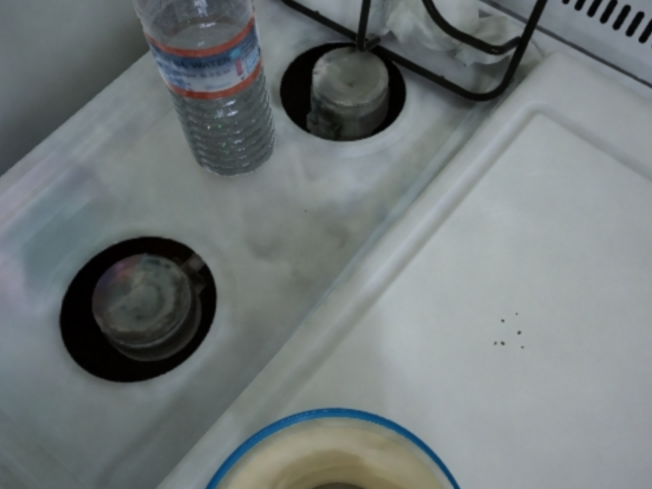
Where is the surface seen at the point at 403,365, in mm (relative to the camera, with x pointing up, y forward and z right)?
(-66, 324, 42)

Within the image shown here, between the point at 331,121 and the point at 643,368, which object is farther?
the point at 331,121

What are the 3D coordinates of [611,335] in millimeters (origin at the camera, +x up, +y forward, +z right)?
(-51, 327, 160)

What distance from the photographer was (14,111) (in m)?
0.465

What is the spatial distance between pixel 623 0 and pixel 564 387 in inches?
11.60

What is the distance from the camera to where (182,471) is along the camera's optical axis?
0.305 m

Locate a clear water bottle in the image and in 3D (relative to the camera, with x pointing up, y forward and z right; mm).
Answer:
(200, 4), at (122, 305, -63)

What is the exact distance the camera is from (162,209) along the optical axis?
0.443 m

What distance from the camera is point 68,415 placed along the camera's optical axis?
0.383m

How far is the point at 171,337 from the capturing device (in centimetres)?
40.2

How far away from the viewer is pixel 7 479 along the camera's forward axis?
0.350 meters

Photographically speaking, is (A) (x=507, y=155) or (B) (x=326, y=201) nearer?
(A) (x=507, y=155)

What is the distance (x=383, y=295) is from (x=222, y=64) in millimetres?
159

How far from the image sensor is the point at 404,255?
354mm

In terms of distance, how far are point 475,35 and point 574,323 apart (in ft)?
0.825

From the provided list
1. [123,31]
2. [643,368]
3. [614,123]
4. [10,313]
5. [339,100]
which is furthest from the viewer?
[123,31]

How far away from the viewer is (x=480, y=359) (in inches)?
12.75

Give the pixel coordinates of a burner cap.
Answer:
[143, 283]

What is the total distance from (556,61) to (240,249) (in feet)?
0.853
